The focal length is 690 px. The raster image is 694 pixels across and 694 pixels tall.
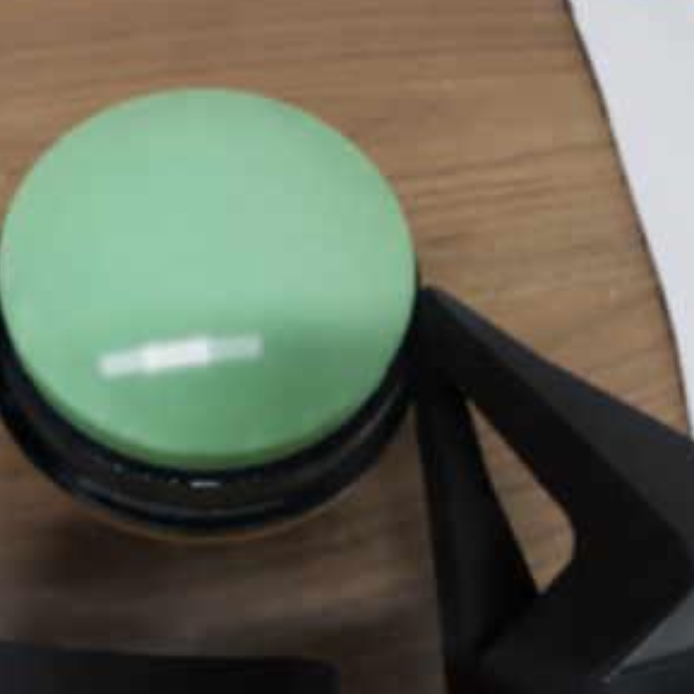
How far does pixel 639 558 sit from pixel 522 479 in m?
0.109

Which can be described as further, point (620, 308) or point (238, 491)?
point (620, 308)

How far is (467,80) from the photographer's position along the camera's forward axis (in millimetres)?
223

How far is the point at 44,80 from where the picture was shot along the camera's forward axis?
0.187m

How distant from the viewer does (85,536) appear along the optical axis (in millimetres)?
142

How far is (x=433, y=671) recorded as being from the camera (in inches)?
5.81

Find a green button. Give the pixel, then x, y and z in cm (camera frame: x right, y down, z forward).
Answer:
(190, 344), at (-2.2, 0.0, 9.6)

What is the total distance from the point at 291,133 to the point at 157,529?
0.237ft

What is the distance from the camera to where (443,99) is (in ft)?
0.709

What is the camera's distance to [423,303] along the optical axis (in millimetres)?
122

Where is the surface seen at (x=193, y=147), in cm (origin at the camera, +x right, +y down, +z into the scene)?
(-2.5, -3.2, 10.7)

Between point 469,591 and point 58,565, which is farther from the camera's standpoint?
point 58,565

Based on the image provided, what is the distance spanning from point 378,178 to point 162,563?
0.304 feet

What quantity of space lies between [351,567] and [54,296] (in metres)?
0.093

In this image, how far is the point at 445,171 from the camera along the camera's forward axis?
204 millimetres

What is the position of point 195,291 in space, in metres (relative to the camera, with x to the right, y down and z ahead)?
(-0.022, -0.008, 0.097)

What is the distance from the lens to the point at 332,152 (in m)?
0.117
